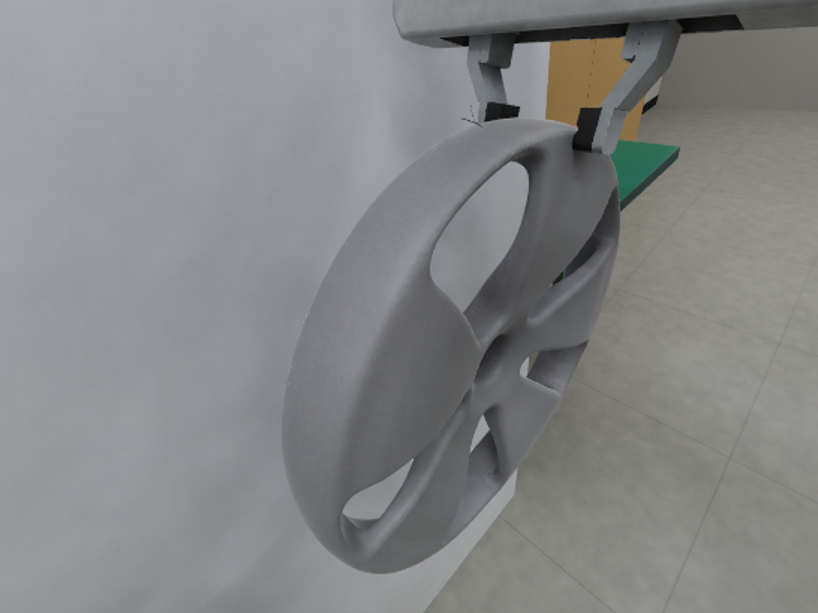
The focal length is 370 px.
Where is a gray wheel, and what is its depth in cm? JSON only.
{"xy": [367, 324], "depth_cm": 13.0}
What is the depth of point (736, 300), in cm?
161.0
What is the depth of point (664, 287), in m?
1.737
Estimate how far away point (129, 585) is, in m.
0.288
